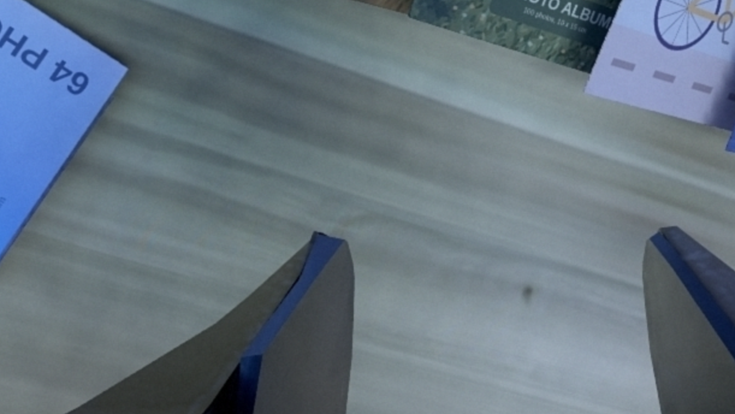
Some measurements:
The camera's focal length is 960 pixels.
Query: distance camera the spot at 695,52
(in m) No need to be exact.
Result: 0.40 metres
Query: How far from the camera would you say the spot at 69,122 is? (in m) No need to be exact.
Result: 0.45 metres
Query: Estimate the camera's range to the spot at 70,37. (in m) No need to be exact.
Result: 0.44 metres
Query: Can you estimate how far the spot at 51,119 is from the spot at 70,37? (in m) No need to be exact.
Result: 0.04 metres
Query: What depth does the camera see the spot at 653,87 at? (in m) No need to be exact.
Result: 0.39 metres
